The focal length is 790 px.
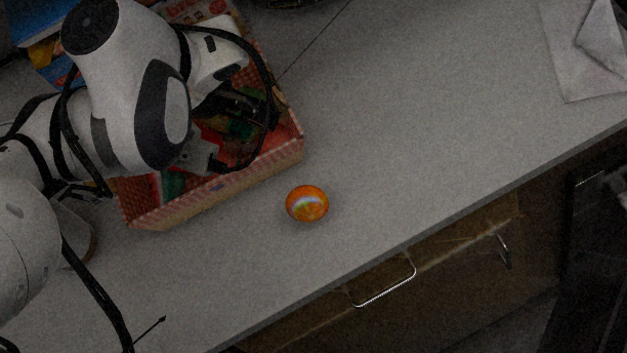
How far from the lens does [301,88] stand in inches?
45.28

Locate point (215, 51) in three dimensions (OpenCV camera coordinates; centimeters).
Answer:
(-10.8, -13.8, 87.2)

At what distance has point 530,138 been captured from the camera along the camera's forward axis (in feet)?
3.384

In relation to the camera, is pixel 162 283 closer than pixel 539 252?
Yes

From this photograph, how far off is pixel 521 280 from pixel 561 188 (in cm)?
39.3

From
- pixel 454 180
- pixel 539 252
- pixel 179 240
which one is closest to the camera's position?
pixel 454 180

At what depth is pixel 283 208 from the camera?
3.561ft

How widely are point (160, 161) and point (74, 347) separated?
1.416ft

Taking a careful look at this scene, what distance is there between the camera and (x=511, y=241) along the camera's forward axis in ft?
4.239

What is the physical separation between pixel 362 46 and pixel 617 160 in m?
0.401

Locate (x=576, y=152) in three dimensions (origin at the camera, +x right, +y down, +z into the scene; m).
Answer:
(0.343, -0.031, 1.030)

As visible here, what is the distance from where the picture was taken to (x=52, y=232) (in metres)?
0.608

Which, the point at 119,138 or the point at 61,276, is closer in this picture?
the point at 119,138

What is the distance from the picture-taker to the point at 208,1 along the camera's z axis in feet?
3.662

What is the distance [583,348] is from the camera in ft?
1.456

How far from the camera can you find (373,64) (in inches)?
44.67

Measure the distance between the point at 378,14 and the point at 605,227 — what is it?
58.0 cm
